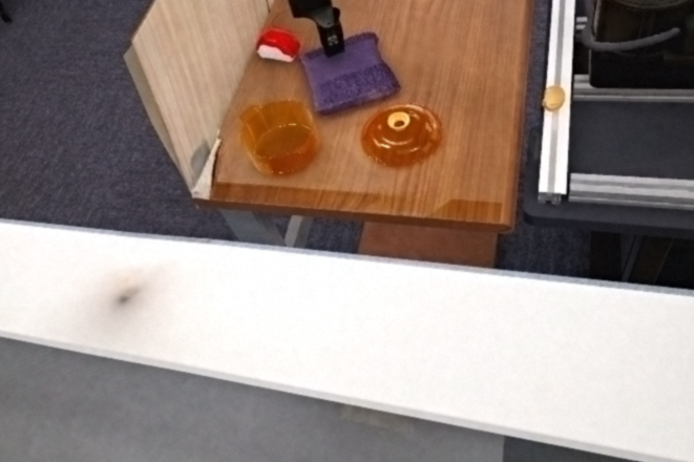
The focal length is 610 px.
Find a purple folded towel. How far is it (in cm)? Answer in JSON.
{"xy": [353, 79], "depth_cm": 71.3}
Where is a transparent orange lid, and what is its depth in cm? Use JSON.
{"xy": [396, 137], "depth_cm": 64.9}
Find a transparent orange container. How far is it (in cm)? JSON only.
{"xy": [280, 148], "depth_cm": 70.1}
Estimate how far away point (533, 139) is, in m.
0.641
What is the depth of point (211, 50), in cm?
71.5
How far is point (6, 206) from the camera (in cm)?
182.3
